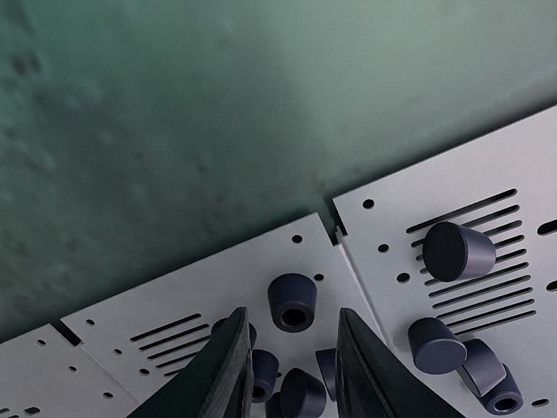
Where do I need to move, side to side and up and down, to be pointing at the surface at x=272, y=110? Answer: left by 0.007 m and up by 0.063 m
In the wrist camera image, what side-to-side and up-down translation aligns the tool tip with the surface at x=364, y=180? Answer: right by 0.024 m and up by 0.040 m
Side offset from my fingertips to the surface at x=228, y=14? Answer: left by 0.018 m
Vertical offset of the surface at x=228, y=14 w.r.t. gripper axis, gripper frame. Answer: up by 0.088 m
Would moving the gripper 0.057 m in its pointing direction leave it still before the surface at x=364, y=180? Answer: nope
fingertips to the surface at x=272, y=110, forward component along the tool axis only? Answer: about 0.025 m
